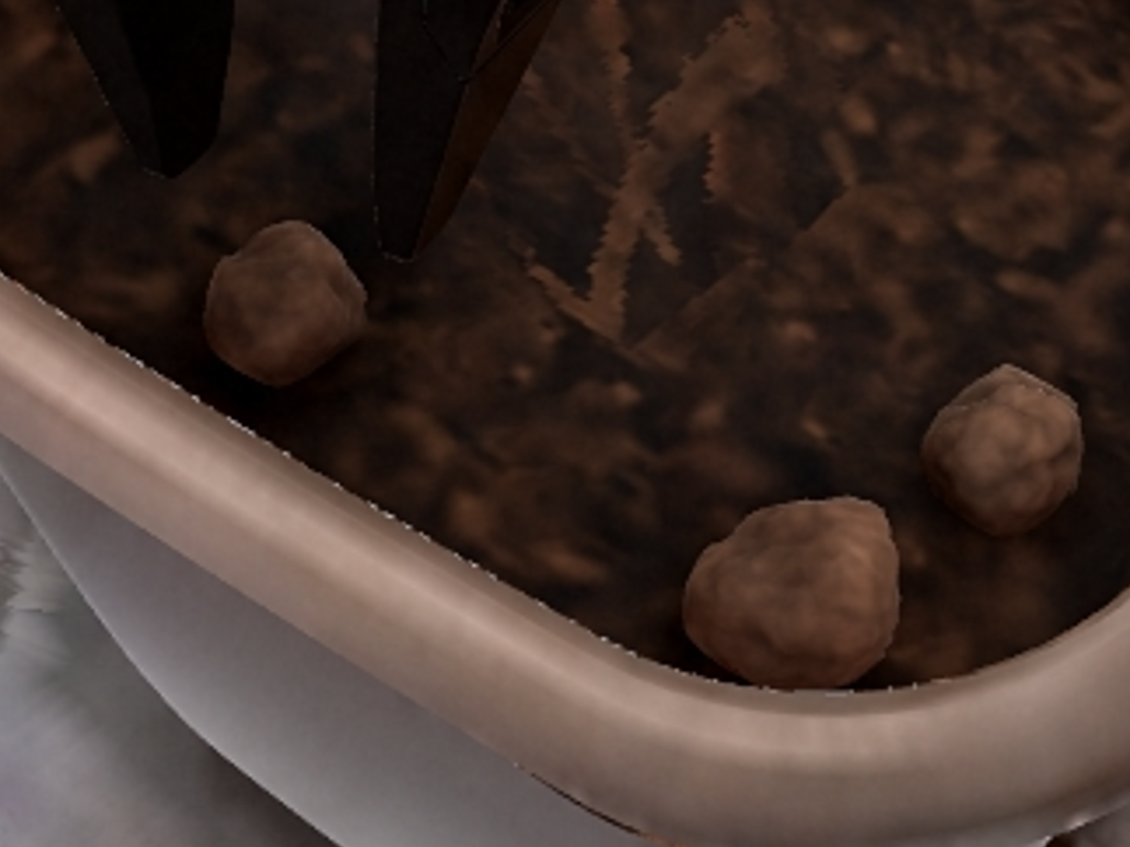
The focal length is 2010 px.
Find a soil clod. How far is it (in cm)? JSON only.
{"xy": [257, 330], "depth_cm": 25.0}
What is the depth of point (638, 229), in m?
0.288
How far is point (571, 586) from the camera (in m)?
0.238
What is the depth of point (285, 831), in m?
0.378
